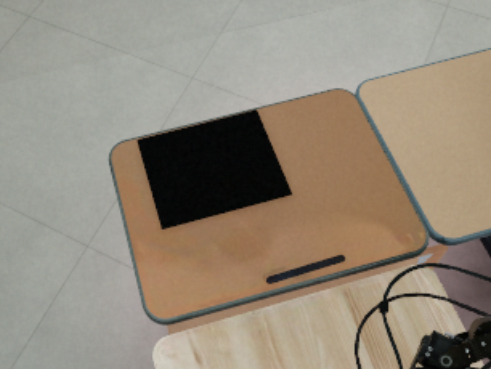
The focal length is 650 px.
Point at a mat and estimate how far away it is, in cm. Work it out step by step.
Pixel: (249, 175)
Edges: (149, 184), (274, 151)
Size in the image = √((274 − 149)² + (184 − 151)²) = 129 px
Real size ≈ 29.8 cm
Depth = focal length × real size ÷ size in the image = 650 × 29.8 ÷ 129 = 150.2 cm
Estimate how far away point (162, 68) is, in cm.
262.8
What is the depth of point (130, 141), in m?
1.541
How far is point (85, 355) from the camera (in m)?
2.003
